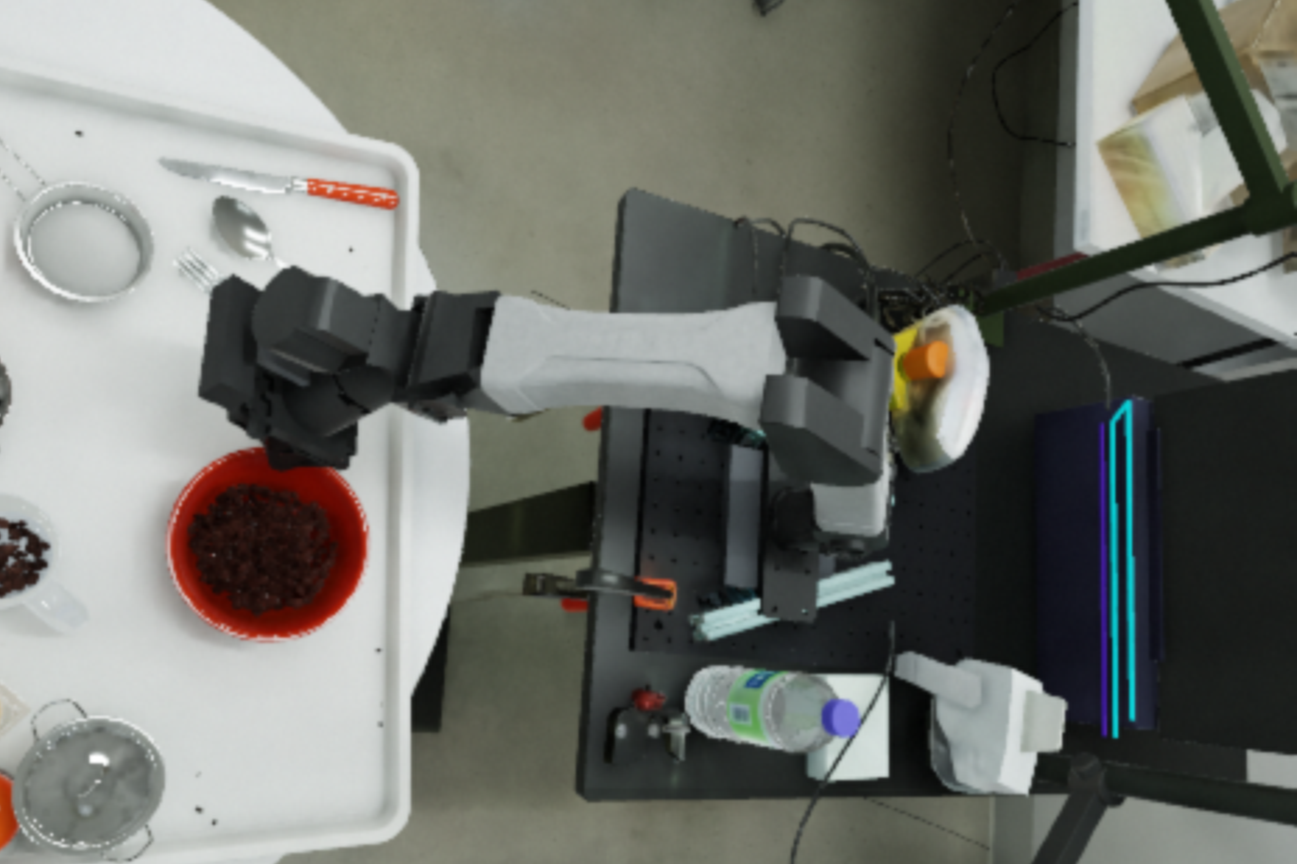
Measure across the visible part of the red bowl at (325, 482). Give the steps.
Physical span ~ 15.9 cm
Edge pixels: (171, 519), (362, 575)
Span in the image = sqrt((362 - 171)**2 + (575 - 519)**2) = 199 px
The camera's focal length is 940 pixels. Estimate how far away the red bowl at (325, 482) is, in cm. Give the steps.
Distance = focal length * physical span / span in the image = 940 * 15.9 / 199 = 75.1 cm
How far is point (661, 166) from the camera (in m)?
1.97
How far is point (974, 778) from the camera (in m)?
0.93
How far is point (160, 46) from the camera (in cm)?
83.0
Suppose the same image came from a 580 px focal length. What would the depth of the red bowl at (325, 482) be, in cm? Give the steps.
Distance = focal length * physical span / span in the image = 580 * 15.9 / 199 = 46.3 cm
